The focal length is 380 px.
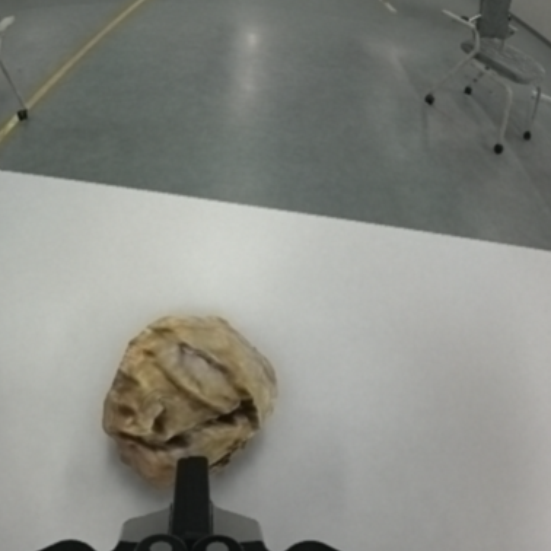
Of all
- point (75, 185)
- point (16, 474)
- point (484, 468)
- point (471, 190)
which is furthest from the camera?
point (471, 190)

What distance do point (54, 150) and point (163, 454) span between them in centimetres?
154.6

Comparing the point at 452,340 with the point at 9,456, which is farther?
the point at 452,340

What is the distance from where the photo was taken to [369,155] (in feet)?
5.122

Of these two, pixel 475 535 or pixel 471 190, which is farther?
pixel 471 190

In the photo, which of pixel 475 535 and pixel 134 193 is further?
pixel 134 193

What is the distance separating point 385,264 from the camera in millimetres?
250

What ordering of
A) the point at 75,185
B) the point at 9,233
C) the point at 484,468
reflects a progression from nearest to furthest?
1. the point at 484,468
2. the point at 9,233
3. the point at 75,185

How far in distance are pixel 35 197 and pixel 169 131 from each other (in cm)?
136.5

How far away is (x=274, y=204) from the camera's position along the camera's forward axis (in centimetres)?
131.0

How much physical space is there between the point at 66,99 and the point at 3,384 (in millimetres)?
1839

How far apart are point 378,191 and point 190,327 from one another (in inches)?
54.63

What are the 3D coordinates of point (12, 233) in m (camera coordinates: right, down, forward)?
(-0.174, -0.022, 0.213)

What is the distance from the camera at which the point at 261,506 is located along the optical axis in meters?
0.159

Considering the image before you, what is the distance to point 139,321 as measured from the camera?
200 mm

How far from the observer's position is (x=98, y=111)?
1.486 m

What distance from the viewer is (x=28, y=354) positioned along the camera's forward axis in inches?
6.86

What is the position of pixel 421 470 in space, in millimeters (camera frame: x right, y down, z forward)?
(80, 103, 178)

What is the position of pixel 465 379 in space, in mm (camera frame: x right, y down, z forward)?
(116, 66, 210)

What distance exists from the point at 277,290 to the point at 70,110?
5.687 feet

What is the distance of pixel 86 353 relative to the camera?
183 mm

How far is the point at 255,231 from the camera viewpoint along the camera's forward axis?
9.80 inches

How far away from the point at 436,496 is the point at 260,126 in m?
1.594
